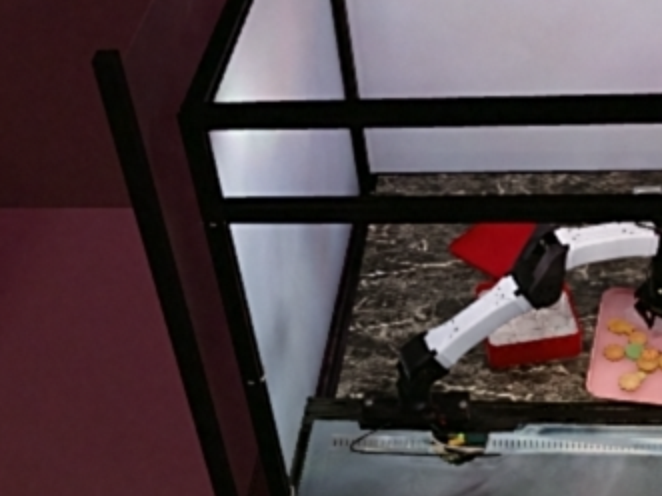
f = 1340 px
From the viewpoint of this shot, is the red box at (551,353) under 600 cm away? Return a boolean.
true
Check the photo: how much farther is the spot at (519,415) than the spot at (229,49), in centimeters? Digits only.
52
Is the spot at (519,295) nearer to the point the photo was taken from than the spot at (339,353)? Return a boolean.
true
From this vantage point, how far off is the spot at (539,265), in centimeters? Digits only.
233
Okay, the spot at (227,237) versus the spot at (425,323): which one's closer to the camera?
spot at (227,237)
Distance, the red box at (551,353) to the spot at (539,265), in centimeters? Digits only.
30
